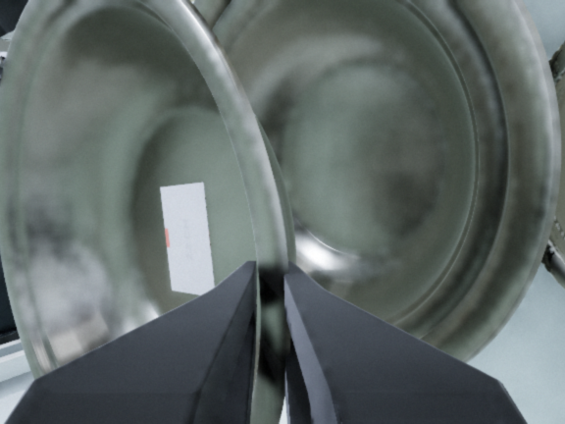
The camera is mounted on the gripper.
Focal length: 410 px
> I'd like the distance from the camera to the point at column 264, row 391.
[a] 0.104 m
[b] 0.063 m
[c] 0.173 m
[a] 0.104 m
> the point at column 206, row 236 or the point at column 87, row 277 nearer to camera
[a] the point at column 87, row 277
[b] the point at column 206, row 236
[b] the point at column 206, row 236
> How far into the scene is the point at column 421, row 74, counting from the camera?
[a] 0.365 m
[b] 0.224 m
[b] 0.224 m
